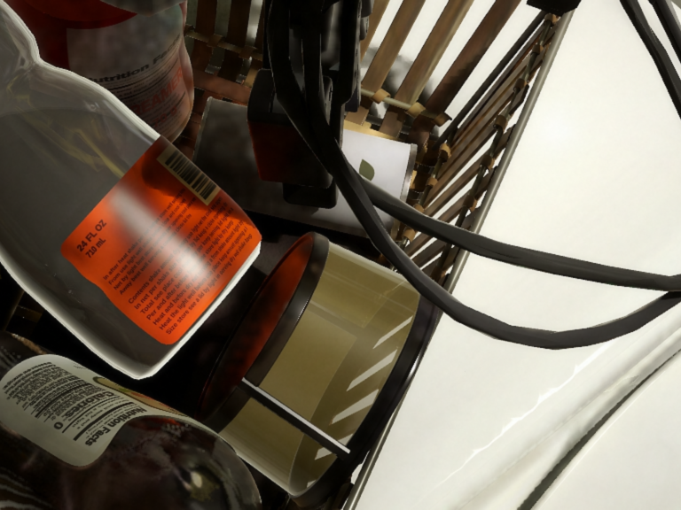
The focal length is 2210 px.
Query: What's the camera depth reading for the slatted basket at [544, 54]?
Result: 34.0 in
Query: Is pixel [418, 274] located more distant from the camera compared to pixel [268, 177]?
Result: No
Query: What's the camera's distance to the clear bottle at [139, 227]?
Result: 32.3 in
